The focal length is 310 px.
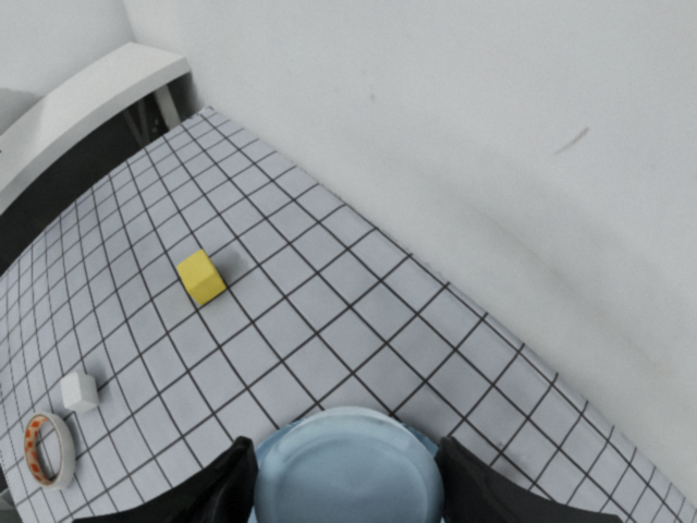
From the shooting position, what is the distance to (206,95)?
484 mm

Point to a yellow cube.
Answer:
[200, 290]

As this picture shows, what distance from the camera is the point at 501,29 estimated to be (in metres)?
0.112

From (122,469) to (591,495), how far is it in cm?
44.1

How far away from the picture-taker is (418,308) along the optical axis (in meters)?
0.277

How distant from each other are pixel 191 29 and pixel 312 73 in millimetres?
315

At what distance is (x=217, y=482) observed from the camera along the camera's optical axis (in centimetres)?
6.2

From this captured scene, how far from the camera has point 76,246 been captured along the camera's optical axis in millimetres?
330

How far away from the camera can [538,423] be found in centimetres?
21.3

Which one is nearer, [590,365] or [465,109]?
[465,109]

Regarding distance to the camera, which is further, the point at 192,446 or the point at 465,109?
the point at 192,446

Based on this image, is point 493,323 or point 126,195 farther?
point 126,195

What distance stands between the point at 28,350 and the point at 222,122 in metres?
0.464

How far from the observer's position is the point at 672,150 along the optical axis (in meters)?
0.079

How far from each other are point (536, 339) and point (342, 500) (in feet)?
0.792

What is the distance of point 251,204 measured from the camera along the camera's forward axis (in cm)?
35.2

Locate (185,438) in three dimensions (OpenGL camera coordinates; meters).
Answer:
(-0.142, -0.154, -0.214)

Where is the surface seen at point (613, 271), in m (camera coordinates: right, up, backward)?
(0.164, -0.006, -0.143)

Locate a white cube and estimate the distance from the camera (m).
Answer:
[84, 399], 0.202 m
